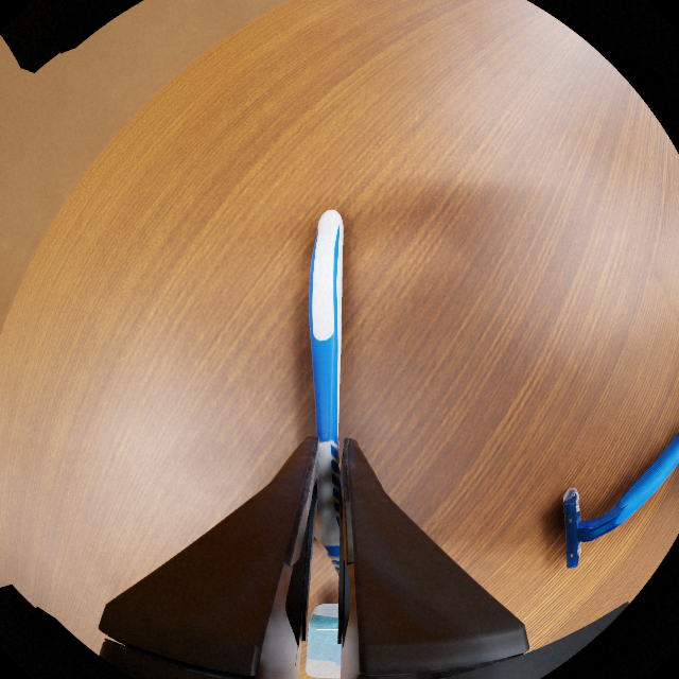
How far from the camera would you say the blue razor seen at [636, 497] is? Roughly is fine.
3 in
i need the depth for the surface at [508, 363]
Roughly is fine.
4 in
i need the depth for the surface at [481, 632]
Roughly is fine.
1 in
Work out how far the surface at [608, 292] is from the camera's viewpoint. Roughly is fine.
4 in
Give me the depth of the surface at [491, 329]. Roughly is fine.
4 in
